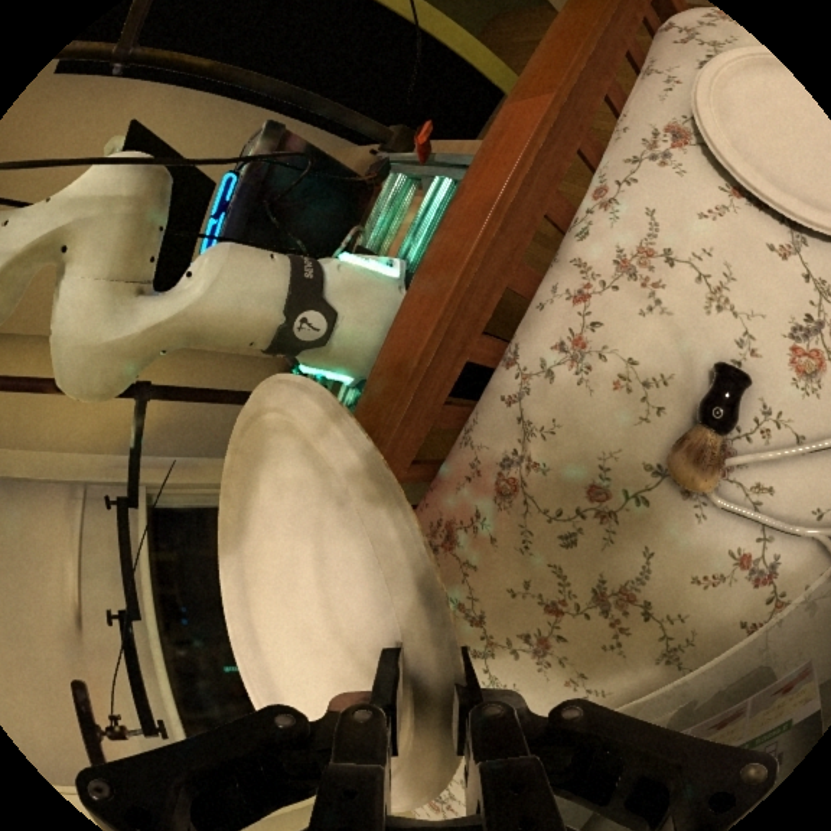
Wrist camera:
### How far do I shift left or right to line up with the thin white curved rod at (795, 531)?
right by 304 mm

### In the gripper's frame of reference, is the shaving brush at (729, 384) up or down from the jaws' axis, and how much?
up by 129 mm

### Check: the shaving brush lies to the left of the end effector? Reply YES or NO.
NO

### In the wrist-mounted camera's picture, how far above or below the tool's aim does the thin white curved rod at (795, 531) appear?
up by 8 mm

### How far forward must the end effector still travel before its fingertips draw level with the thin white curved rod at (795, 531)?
50 mm

